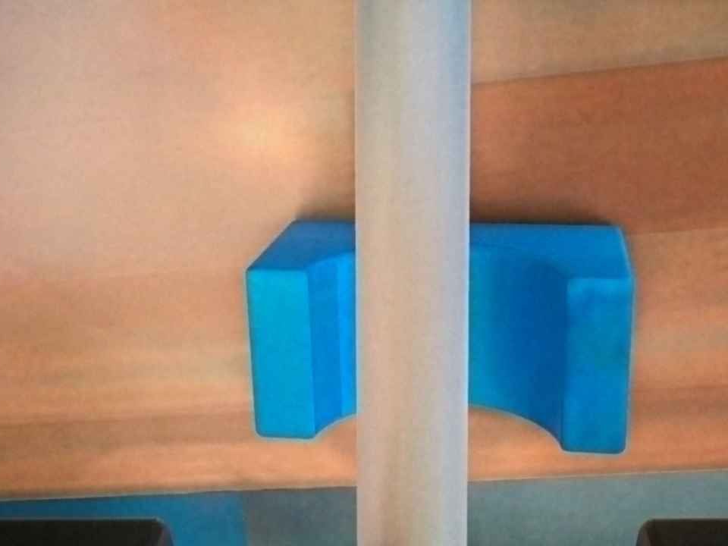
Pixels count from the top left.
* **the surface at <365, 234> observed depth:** 14 centimeters
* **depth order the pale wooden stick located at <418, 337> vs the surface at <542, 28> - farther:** The surface at <542, 28>
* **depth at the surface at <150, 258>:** 21 centimeters
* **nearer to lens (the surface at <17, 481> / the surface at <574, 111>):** The surface at <574, 111>
